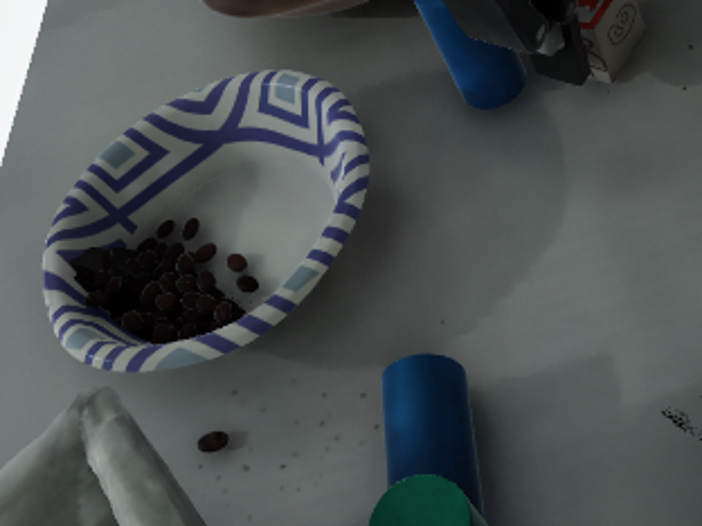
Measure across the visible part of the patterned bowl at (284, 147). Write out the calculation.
Actual size ≈ 14.5 cm
Edges: (52, 326), (359, 121)
Apparent size = √((359 - 52)² + (326 - 121)²) = 369 px
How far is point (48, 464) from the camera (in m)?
0.320
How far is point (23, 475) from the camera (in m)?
0.320
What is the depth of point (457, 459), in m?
0.336
